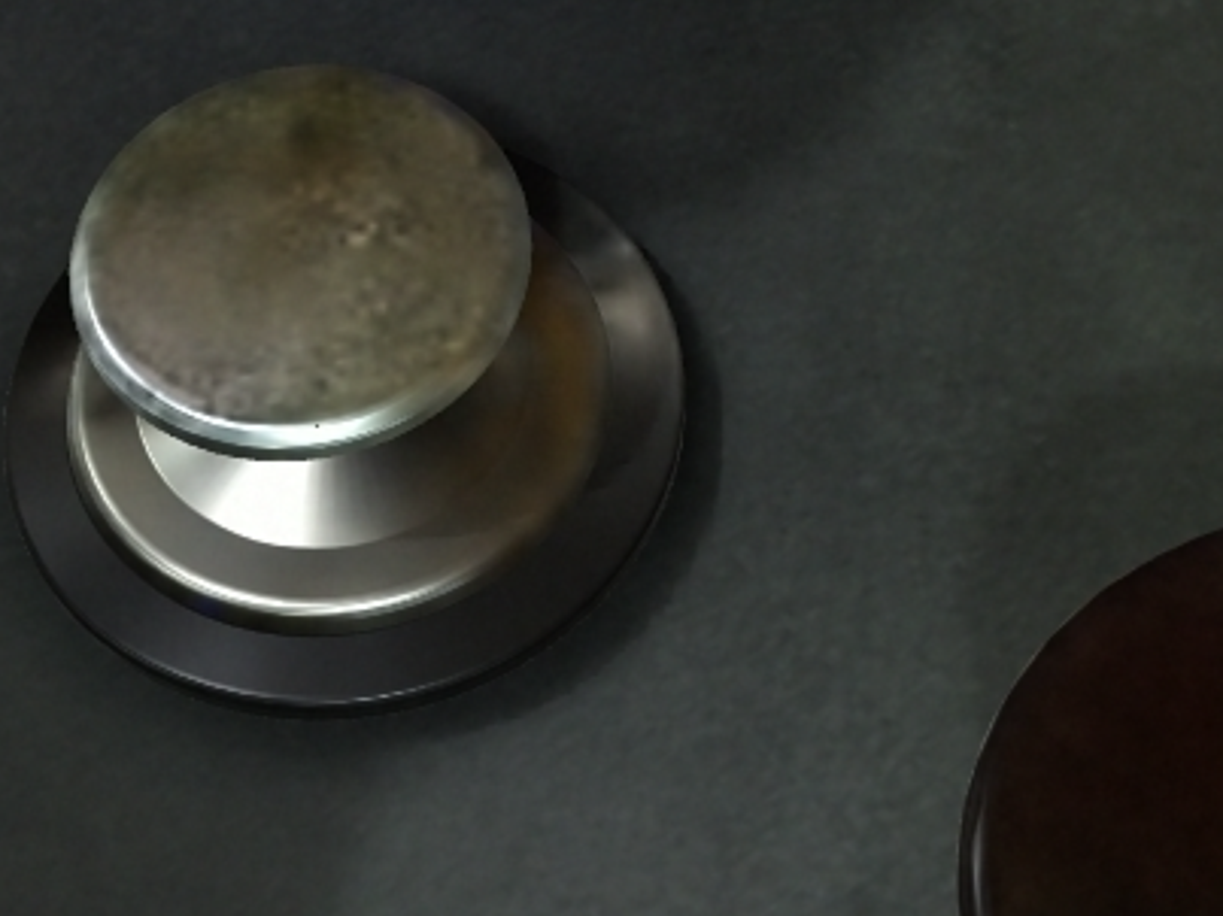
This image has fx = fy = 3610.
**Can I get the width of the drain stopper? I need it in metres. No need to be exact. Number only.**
0.07

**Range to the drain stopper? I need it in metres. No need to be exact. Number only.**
0.42

